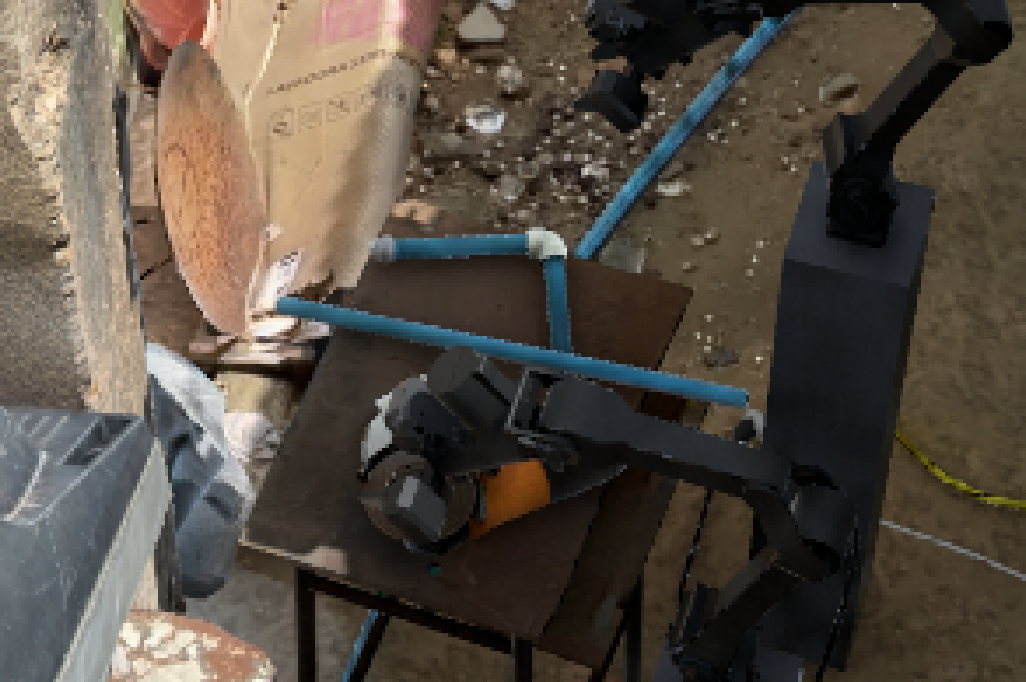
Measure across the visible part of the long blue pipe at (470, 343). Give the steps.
Real span ≈ 52.7 cm
Endpoints: (277, 304), (749, 400)
Span in pixels = √((749 − 277)² + (400 − 304)²) = 482 px
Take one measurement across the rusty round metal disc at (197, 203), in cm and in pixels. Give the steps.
Real span ≈ 36.8 cm
Endpoints: (180, 42), (210, 324)
Span in pixels = √((210 − 180)² + (324 − 42)²) = 284 px
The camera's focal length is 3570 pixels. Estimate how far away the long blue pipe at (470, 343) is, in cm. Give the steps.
Depth = focal length × real span ÷ span in pixels = 3570 × 52.7 ÷ 482 = 390.3 cm
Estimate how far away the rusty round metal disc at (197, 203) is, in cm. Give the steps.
Depth = focal length × real span ÷ span in pixels = 3570 × 36.8 ÷ 284 = 462.6 cm
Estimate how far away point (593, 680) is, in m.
4.29
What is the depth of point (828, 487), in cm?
329.1
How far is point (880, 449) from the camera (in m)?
4.15
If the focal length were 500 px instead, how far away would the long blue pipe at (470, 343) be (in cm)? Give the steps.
Depth = focal length × real span ÷ span in pixels = 500 × 52.7 ÷ 482 = 54.7 cm
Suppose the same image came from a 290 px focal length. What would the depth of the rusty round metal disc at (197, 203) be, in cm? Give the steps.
Depth = focal length × real span ÷ span in pixels = 290 × 36.8 ÷ 284 = 37.6 cm
